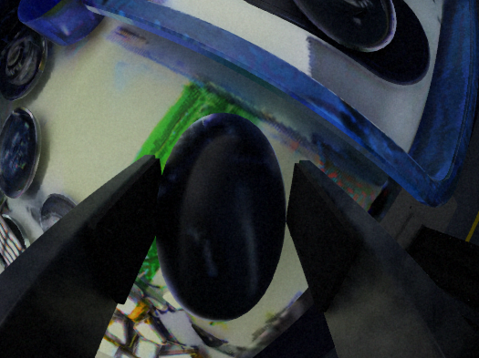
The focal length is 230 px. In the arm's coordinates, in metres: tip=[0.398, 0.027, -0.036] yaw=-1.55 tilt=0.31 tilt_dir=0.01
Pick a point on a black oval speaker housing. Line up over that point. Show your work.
Black oval speaker housing: at (337, 7)
Spot straight below the gripper: (227, 179)
Gap right in the picture ≈ 0.066 m
Gap up in the picture ≈ 0.115 m
Picture right, in the arm's axes = (cos(yaw), sin(yaw)) = (cos(-1.55), sin(-1.55)) = (0.021, -1.000)
Picture up, in the arm's axes = (-sin(yaw), cos(yaw)) = (1.000, 0.021)
Move = gap right × picture right + gap up × picture up = 0.066 × (0.021, -1.000) + 0.115 × (1.000, 0.021) = (0.116, -0.064) m
Target = tip + move = (0.398, 0.027) + (0.116, -0.064) = (0.514, -0.037) m
Length of the move = √(0.116² + (-0.064)²) = 0.132 m
Already lined up (within 0.02 m)? 0.132 ≥ 0.02, so no
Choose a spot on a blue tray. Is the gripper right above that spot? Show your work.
Blue tray: at (336, 88)
Spot straight below the gripper: (227, 179)
Gap right in the picture ≈ 0.063 m
Gap up in the picture ≈ 0.058 m
Picture right, in the arm's axes = (cos(yaw), sin(yaw)) = (cos(-1.55), sin(-1.55)) = (0.021, -1.000)
Picture up, in the arm's axes = (-sin(yaw), cos(yaw)) = (1.000, 0.021)
Move = gap right × picture right + gap up × picture up = 0.063 × (0.021, -1.000) + 0.058 × (1.000, 0.021) = (0.059, -0.062) m
Target = tip + move = (0.398, 0.027) + (0.059, -0.062) = (0.457, -0.035) m
Length of the move = √(0.059² + (-0.062)²) = 0.086 m
Lined up (within 0.02 m)? 0.086 ≥ 0.02, so no
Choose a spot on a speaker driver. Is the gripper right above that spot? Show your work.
Speaker driver: at (24, 56)
Spot straight below the gripper: (227, 179)
Gap right in the picture ≈ -0.175 m
Gap up in the picture ≈ 0.099 m
Picture right, in the arm's axes = (cos(yaw), sin(yaw)) = (cos(-1.55), sin(-1.55)) = (0.021, -1.000)
Picture up, in the arm's axes = (-sin(yaw), cos(yaw)) = (1.000, 0.021)
Move = gap right × picture right + gap up × picture up = -0.175 × (0.021, -1.000) + 0.099 × (1.000, 0.021) = (0.095, 0.177) m
Target = tip + move = (0.398, 0.027) + (0.095, 0.177) = (0.493, 0.204) m
Length of the move = √(0.095² + 0.177²) = 0.201 m
Lined up (within 0.02 m)? 0.201 ≥ 0.02, so no
